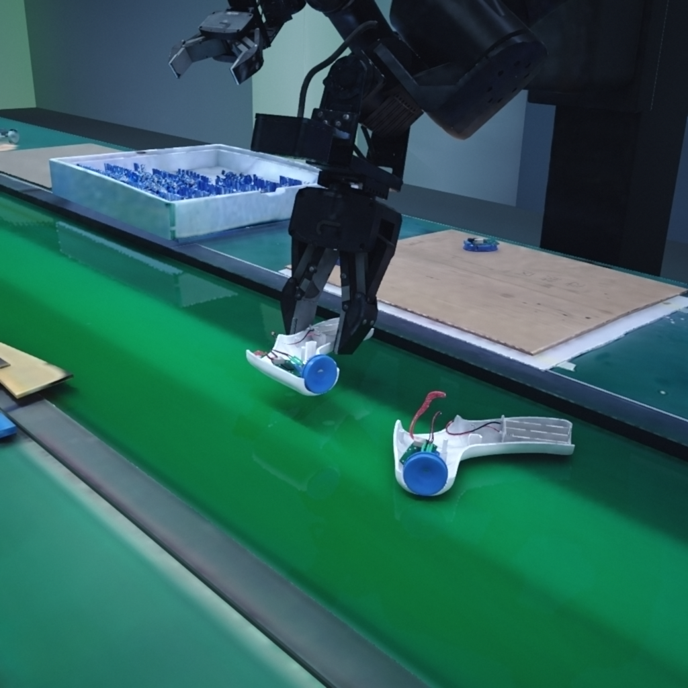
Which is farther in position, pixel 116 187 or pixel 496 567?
pixel 116 187

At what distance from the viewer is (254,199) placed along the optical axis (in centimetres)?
114.1

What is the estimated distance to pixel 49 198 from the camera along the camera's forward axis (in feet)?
4.432

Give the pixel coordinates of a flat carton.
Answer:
(29, 367)

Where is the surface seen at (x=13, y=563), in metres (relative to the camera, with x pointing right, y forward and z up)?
(-0.196, 0.481, -0.130)

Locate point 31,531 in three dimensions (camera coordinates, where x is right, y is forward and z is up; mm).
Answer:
(-196, 510, -118)

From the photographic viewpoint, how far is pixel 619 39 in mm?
1107

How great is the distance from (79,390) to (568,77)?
0.765 metres

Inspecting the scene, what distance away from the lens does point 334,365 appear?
0.624 metres

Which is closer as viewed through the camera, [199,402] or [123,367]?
[199,402]

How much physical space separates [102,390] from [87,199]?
24.49 inches

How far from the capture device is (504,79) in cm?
63.3

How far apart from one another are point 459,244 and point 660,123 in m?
0.439

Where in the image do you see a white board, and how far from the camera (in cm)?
(618, 328), 82.9 cm

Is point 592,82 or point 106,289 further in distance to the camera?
point 592,82

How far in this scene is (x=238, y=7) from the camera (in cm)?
119.8

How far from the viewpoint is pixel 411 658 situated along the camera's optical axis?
1.361 feet

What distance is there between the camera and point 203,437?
62.7 cm

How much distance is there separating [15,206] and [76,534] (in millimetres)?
985
